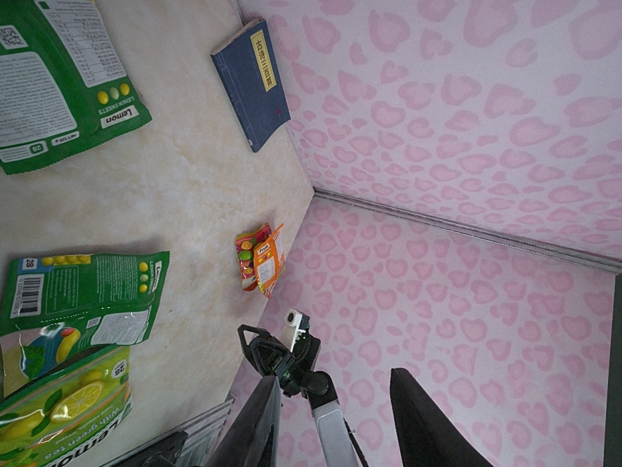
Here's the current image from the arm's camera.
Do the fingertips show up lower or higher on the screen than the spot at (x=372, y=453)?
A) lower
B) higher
B) higher
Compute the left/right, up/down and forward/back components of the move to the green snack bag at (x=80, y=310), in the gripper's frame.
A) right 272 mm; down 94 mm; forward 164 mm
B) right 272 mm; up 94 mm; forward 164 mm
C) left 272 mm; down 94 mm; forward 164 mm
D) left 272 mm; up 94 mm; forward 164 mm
C) left 272 mm; down 94 mm; forward 164 mm
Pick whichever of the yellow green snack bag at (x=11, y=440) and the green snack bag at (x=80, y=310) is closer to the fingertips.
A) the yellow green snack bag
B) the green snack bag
B) the green snack bag
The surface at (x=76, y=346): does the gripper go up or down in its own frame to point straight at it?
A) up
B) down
B) down
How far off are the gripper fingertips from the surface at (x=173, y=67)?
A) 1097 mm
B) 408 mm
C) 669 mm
B) 408 mm
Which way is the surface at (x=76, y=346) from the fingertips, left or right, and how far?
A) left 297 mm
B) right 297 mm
A) left 297 mm
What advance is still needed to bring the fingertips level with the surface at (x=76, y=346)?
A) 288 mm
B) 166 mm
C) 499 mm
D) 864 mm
B) 166 mm
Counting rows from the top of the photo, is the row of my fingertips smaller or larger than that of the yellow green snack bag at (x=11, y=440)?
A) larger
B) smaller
B) smaller
